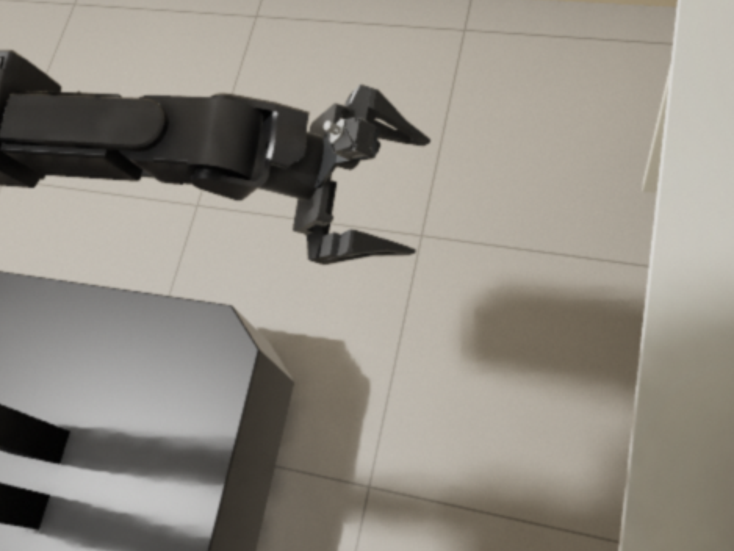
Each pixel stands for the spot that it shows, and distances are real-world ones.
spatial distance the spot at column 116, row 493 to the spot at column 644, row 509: 0.84 meters
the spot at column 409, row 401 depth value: 1.50 meters
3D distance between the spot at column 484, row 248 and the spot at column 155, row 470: 0.68 meters
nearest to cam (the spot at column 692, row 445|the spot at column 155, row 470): the spot at column 692, row 445
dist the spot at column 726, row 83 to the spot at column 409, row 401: 0.84 meters
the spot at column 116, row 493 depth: 1.28 meters
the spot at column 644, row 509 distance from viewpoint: 0.68 meters
